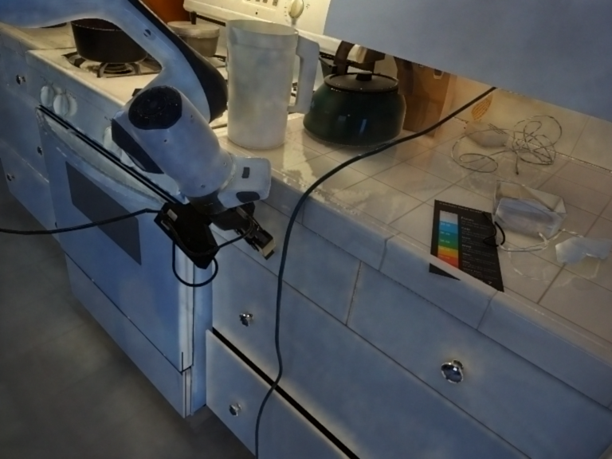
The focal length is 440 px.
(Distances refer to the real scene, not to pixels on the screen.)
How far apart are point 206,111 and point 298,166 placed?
0.214m

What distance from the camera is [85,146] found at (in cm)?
111.7

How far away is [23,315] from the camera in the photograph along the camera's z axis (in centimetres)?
160.9

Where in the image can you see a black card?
(465, 254)

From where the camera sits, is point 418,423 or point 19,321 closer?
point 418,423

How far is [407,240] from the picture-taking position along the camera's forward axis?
25.17 inches

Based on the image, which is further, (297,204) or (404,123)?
(404,123)

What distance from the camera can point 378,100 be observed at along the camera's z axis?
0.861 meters

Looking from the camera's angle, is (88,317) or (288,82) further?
(88,317)

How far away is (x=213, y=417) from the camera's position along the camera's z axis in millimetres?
1366

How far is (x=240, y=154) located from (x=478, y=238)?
0.432 meters

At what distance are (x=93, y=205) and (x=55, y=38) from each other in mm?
576

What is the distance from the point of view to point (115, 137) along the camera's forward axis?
1.980 ft

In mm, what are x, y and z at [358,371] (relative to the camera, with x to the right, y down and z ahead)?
(93, 254, 786)

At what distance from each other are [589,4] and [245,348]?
91.0cm

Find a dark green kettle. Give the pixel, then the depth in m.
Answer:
(342, 99), 0.864 m

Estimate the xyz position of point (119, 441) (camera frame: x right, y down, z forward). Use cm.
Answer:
(-54.0, 61.1, 127.1)

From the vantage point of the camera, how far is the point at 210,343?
1.115 m

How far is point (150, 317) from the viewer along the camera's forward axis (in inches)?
46.68

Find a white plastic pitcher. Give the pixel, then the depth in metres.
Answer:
(272, 80), 0.769 metres
